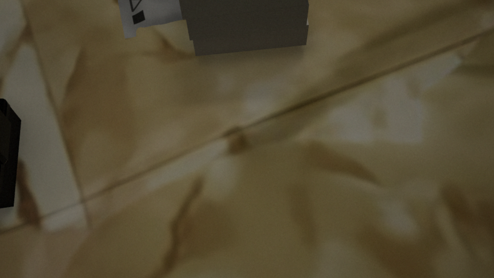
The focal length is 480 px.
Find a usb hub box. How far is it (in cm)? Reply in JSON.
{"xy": [287, 17], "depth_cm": 26.9}
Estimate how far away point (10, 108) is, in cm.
28.2
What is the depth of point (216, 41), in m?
0.29
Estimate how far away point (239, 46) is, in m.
0.29
